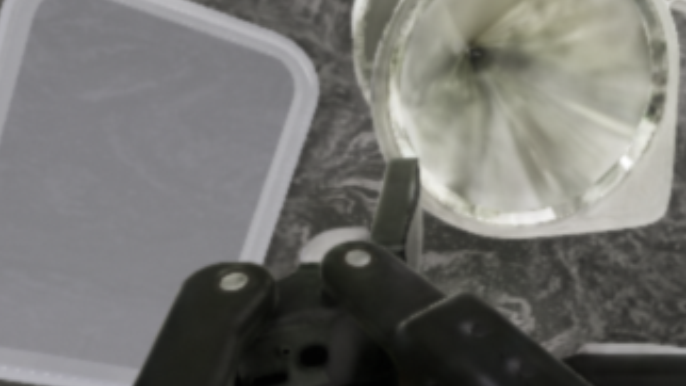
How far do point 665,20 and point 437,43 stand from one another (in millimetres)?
83

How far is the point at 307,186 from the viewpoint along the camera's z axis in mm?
408

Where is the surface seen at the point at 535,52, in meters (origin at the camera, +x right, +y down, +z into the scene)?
(0.080, -0.058, 0.269)

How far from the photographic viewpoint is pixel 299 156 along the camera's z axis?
0.401 m

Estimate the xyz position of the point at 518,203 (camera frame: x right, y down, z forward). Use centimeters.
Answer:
(6.5, 0.4, 24.4)

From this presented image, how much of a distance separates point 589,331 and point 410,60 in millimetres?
320

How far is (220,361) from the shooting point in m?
0.098

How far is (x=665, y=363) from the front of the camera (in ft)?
0.292

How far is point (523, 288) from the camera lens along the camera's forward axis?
450 millimetres

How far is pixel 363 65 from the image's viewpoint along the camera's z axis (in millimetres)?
294

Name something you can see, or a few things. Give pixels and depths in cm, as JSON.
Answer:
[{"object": "cone-shaped coffee filter", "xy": [514, 77], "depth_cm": 27.9}, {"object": "translucent plastic lid", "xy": [137, 188], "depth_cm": 39.7}]

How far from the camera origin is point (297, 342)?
0.375 feet

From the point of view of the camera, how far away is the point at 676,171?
0.430 meters
